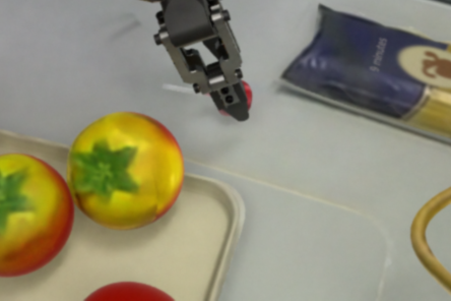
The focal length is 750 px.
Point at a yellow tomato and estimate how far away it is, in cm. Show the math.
Location: (117, 169)
Edge pixels: (83, 212), (167, 128)
Apparent size = sqrt((167 - 83)**2 + (212 - 128)**2) = 119 px
Real size ~ 7.2 cm
Distance from the camera = focal length * real size / apparent size = 750 * 7.2 / 119 = 45.4 cm
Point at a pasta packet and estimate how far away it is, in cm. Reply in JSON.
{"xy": [360, 45], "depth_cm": 56.2}
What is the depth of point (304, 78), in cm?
55.2
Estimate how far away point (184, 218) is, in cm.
49.3
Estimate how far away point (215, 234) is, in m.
0.486
